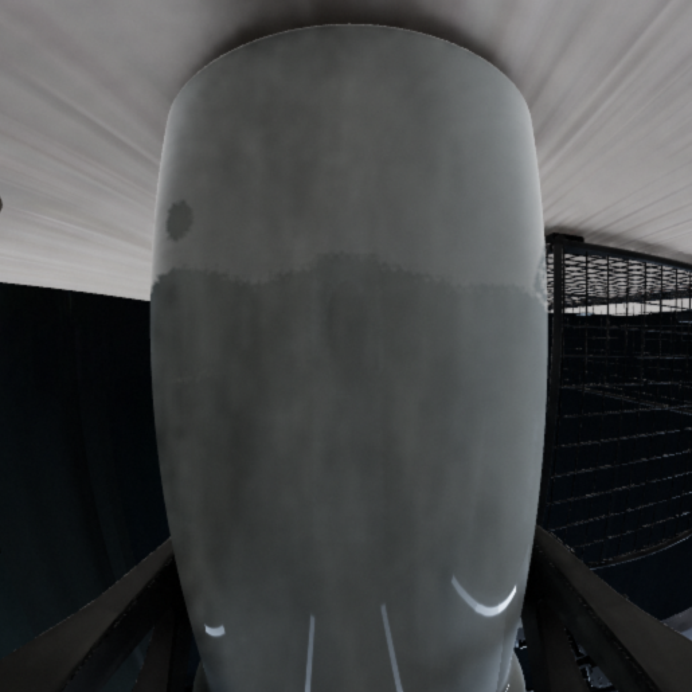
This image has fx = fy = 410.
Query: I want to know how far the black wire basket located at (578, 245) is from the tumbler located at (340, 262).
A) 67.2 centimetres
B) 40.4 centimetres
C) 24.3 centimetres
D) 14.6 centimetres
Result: D
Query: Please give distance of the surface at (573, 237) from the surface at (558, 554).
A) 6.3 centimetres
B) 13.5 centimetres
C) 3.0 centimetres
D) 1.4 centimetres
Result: B
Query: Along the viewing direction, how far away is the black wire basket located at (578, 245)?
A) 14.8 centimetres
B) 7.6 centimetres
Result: A
